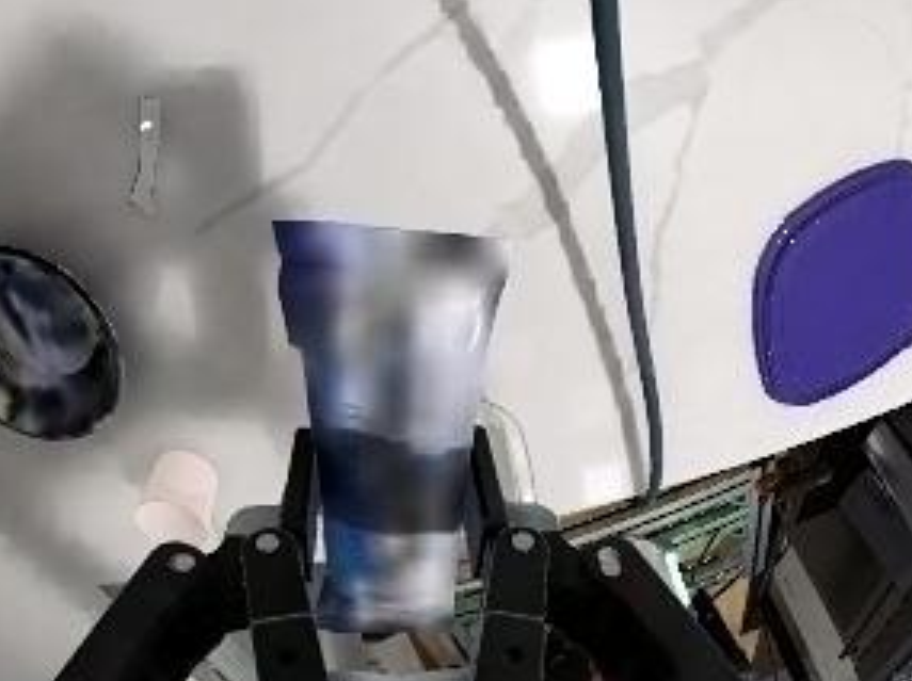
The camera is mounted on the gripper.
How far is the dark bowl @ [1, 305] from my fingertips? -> 27.3 cm
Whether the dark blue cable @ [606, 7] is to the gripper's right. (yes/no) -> Yes
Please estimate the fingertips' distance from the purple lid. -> 33.4 cm
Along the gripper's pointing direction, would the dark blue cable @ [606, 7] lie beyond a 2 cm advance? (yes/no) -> Yes
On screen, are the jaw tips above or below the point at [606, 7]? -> Below
